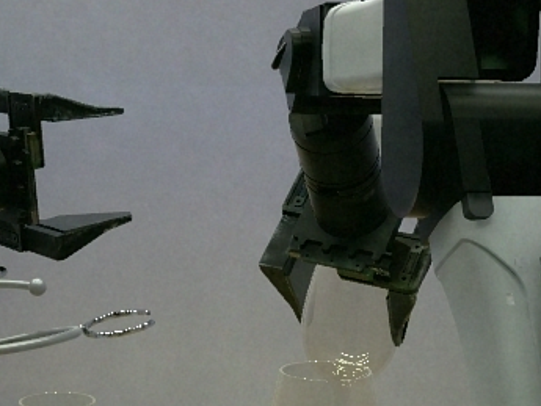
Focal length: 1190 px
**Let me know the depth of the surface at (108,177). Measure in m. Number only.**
1.34

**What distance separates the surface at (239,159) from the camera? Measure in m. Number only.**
1.29

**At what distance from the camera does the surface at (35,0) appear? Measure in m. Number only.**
1.35

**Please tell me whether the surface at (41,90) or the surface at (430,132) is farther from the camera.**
surface at (41,90)

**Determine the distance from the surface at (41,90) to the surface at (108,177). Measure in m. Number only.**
0.13

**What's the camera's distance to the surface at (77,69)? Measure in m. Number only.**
1.34

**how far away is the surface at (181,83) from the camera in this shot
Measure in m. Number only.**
1.30

